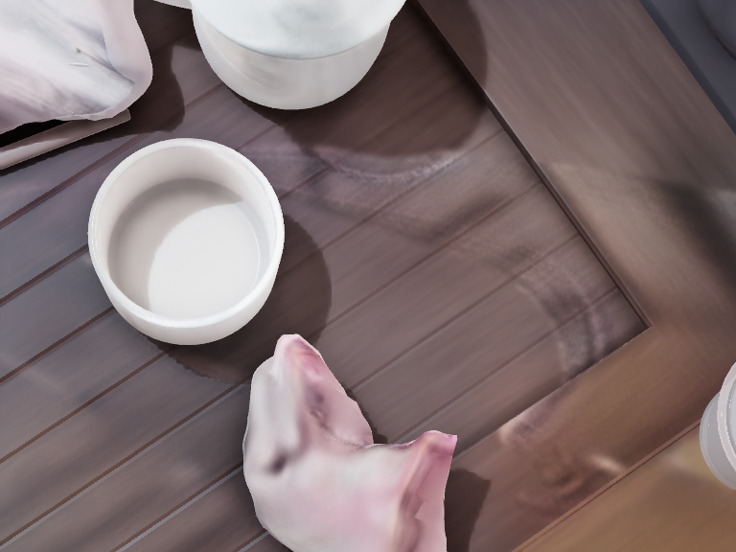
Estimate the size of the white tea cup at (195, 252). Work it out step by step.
True span ≈ 8.2 cm
Edge pixels: (145, 147), (233, 332)
Span in the image = √((233 − 145)² + (332 − 147)²) = 205 px
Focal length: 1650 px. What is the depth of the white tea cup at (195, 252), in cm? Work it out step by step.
Depth = focal length × true span / span in the image = 1650 × 8.2 / 205 = 66.0 cm
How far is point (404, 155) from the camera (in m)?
0.714
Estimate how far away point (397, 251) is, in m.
0.705
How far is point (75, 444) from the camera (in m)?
0.677
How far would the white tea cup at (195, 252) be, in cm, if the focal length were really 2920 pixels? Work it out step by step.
Depth = focal length × true span / span in the image = 2920 × 8.2 / 205 = 116.8 cm
